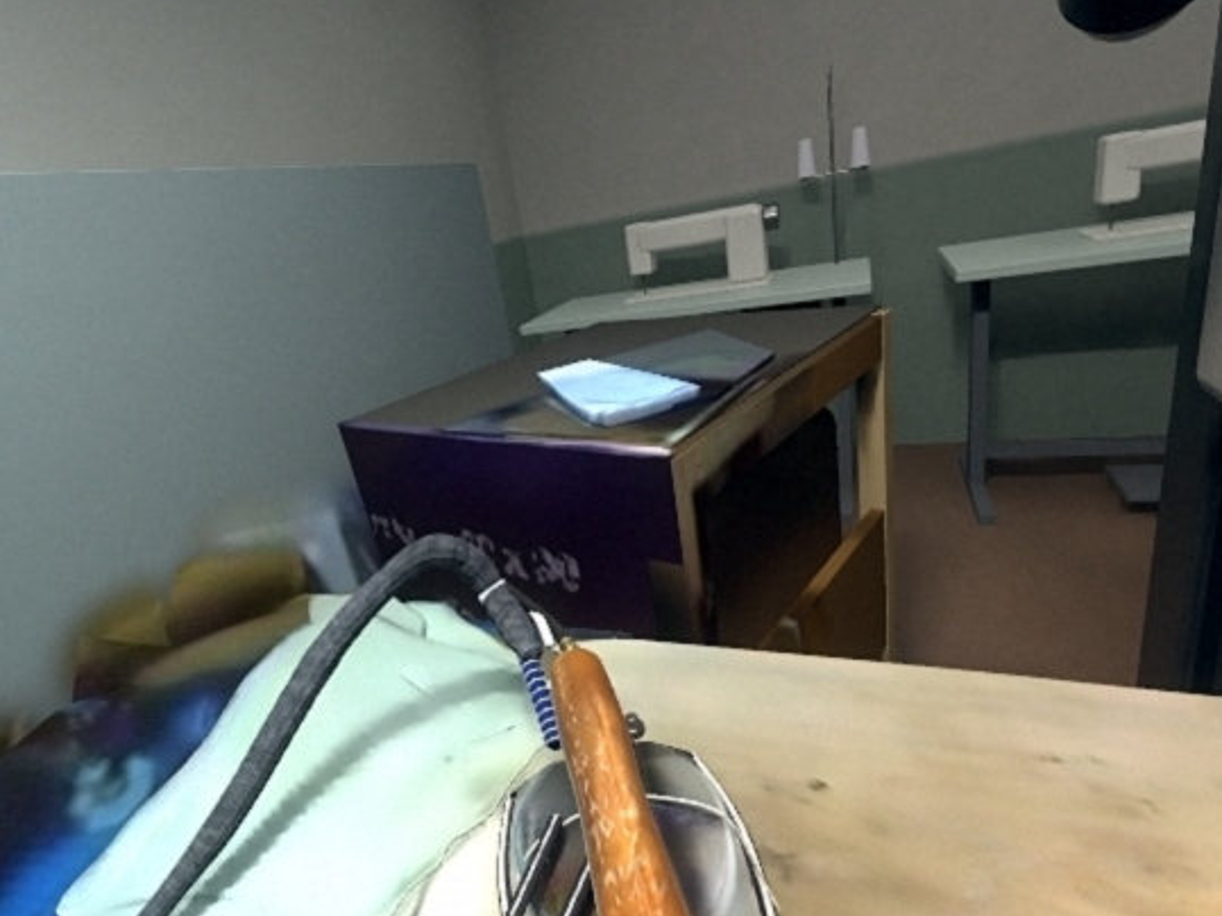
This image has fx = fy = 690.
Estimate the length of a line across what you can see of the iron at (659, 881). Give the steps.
Actual span ≈ 13.4 cm
Opposite edges: (499, 907), (761, 865)
Span in pixels = sqrt((761 - 499)^2 + (907 - 865)^2) = 265 px
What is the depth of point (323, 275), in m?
0.948
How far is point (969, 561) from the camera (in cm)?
189.5
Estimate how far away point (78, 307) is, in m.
0.651
